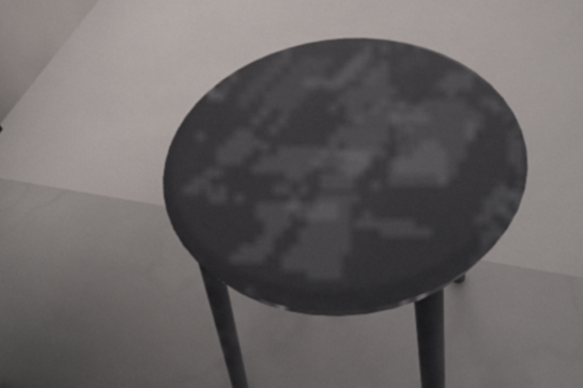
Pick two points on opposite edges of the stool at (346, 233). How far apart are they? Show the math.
Actual size ≈ 27.5 cm
Edges: (162, 180), (469, 269)
Size in pixels = sqrt((469 - 162)^2 + (269 - 180)^2) = 320 px
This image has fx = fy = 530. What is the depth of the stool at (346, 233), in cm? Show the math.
Distance from the camera = focal length * actual size / size in pixels = 530 * 27.5 / 320 = 45.5 cm
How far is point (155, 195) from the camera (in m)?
1.120
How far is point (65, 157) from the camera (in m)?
1.260
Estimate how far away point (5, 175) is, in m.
1.268
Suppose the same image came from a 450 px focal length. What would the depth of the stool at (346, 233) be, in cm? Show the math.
Distance from the camera = focal length * actual size / size in pixels = 450 * 27.5 / 320 = 38.7 cm
